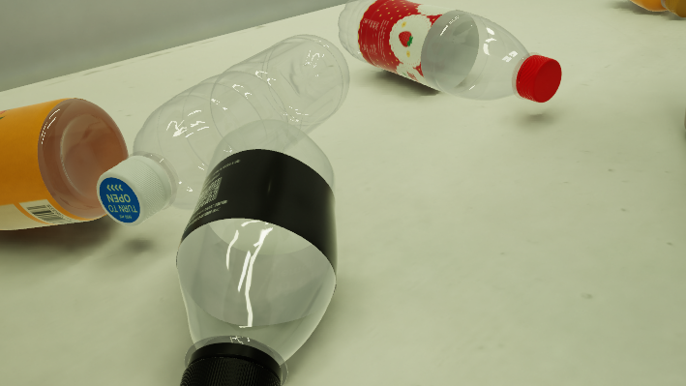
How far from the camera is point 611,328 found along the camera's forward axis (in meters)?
0.256

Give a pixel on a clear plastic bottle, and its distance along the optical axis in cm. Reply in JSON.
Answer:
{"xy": [378, 34], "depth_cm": 54.7}

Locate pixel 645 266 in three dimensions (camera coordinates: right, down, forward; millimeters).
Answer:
(139, 34, 293)

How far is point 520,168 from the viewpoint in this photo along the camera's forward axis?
39.4 cm

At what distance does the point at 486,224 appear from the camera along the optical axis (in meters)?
0.334

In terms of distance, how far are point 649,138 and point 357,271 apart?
0.245 m

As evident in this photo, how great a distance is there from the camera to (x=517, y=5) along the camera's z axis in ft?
2.786

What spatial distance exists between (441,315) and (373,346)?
0.113 feet

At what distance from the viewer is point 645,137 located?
427 mm

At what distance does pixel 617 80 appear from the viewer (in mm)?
540

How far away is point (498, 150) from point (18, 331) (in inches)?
11.67

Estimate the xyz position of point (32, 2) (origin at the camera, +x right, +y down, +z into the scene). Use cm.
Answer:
(-30.2, -18.6, 62.0)

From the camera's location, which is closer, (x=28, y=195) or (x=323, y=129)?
(x=28, y=195)

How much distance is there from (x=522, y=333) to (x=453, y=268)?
53 mm

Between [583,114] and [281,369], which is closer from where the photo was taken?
[281,369]

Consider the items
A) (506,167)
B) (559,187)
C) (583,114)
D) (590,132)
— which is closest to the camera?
(559,187)

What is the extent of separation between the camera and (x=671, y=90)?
51.1 centimetres

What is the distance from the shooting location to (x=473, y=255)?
1.011ft
